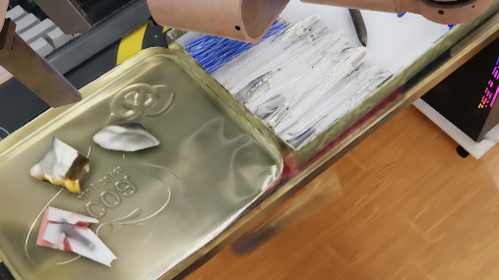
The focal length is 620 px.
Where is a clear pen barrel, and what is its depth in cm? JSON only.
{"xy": [330, 39], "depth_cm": 63.9}
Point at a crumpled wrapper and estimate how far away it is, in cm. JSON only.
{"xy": [58, 159], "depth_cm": 60.4}
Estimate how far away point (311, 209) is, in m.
1.392
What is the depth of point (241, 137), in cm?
61.7
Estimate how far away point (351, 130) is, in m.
0.615
